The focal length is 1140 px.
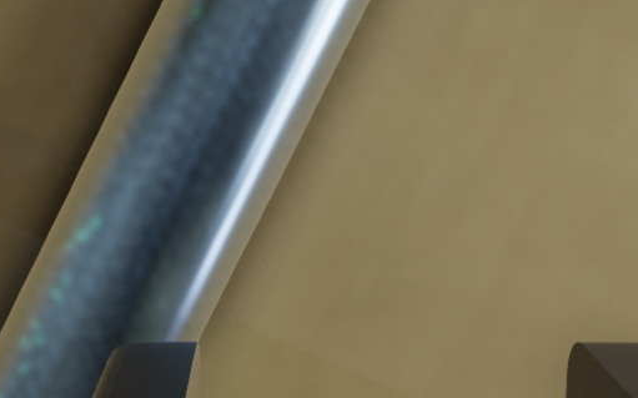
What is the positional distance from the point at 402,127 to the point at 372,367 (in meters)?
0.03

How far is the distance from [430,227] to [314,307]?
1.8 cm

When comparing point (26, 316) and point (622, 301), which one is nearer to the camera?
point (26, 316)

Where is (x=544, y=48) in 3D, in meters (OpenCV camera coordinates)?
(0.028, -0.019, 0.142)

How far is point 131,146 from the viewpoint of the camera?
0.12 metres

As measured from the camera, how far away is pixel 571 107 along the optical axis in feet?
0.47

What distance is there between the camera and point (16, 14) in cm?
13.7

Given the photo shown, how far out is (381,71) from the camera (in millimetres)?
141

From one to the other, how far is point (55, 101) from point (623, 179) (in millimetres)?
72

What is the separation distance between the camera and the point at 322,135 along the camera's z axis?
14.2 centimetres

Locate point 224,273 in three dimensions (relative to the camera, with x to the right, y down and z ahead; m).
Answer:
(-0.011, 0.008, 0.126)

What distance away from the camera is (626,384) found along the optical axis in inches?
3.24

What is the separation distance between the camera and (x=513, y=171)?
14.4 cm

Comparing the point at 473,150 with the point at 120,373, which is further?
the point at 473,150

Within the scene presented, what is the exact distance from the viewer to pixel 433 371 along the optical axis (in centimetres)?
14.8

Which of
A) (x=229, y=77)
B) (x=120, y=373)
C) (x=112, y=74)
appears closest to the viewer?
(x=120, y=373)

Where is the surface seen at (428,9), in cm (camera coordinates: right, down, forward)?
(1.3, -2.3, 14.0)

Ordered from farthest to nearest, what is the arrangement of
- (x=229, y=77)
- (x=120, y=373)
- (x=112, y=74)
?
1. (x=112, y=74)
2. (x=229, y=77)
3. (x=120, y=373)

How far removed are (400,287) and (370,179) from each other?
0.01 m

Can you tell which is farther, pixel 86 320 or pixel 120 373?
pixel 86 320

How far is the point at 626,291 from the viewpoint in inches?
5.82

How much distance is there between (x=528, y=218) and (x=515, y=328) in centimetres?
1.4

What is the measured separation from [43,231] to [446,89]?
5.3 centimetres
